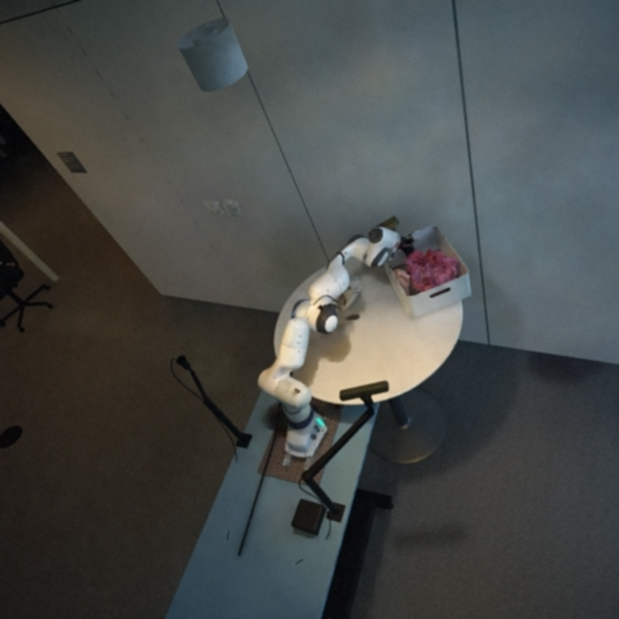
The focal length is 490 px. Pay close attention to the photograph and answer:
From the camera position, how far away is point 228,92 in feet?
8.091

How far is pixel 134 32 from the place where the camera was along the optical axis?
2.404 metres

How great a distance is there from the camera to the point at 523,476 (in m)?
2.703

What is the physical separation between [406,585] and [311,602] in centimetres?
94.3

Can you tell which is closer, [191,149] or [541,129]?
[541,129]

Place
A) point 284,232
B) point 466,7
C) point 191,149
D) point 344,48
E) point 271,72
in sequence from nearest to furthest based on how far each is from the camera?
point 466,7 < point 344,48 < point 271,72 < point 191,149 < point 284,232

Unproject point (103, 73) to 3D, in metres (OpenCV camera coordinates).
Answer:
(-1.140, -1.306, 2.715)

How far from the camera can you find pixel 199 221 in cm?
349.4

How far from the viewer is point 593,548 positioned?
239.6 centimetres

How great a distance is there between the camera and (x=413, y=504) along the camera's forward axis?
279.9 centimetres

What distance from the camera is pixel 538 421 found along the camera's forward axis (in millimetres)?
2864

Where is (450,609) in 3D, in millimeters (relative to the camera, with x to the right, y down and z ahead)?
(698, 1490, 2430)

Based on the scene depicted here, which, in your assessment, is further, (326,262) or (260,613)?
(326,262)

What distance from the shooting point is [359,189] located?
2633 millimetres

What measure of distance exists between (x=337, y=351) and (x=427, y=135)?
1.061m

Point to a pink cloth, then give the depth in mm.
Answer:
(418,263), 2302 mm

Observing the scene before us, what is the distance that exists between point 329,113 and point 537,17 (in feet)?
3.108

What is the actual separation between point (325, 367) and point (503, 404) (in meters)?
1.380
